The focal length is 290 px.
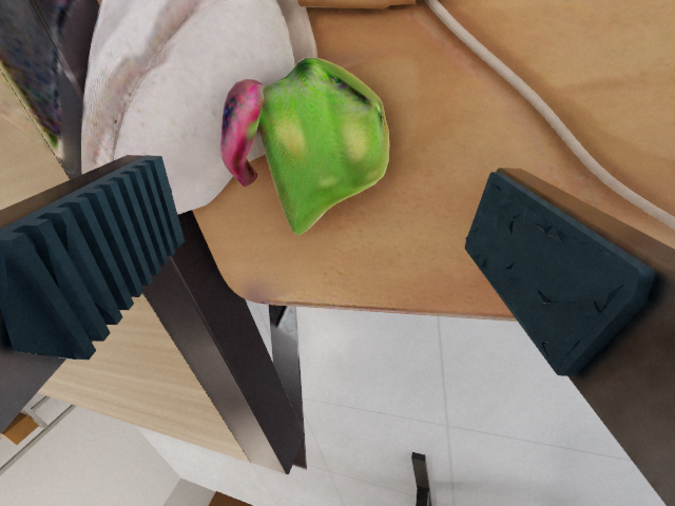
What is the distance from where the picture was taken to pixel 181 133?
0.14 metres

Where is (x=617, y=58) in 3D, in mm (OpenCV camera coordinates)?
(91, -64, 100)

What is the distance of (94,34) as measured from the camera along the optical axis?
0.13 meters

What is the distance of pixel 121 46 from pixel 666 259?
0.18 metres

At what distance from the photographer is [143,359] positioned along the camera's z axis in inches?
11.17

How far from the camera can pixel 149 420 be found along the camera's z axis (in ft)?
1.23

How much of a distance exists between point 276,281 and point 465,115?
0.476 ft

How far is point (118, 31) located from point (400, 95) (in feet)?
0.41

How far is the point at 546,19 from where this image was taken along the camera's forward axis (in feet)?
0.33

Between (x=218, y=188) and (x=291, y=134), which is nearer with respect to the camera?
(x=291, y=134)

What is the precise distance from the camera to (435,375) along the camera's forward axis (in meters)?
1.27

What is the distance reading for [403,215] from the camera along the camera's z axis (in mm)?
149

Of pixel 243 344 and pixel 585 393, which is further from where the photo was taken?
pixel 243 344

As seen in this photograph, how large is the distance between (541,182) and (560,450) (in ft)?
5.61

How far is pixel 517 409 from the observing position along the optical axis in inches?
48.08

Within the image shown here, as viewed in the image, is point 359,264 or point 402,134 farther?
point 359,264

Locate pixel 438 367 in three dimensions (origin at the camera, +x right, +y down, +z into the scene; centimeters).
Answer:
(41.5, 47.8, 123.6)
